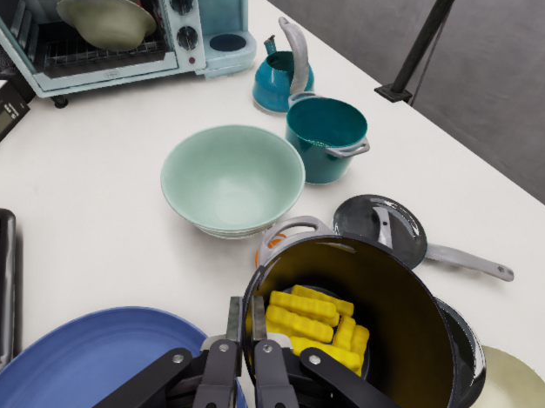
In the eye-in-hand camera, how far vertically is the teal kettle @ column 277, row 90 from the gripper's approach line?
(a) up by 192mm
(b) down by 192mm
a

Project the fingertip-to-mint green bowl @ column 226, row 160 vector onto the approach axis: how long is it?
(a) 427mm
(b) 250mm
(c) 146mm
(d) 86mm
b

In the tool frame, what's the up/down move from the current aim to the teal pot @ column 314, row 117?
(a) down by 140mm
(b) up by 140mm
b

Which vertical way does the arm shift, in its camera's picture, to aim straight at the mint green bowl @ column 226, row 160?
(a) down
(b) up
b

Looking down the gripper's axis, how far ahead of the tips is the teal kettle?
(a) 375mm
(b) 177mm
a

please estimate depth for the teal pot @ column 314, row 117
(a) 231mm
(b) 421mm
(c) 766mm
b

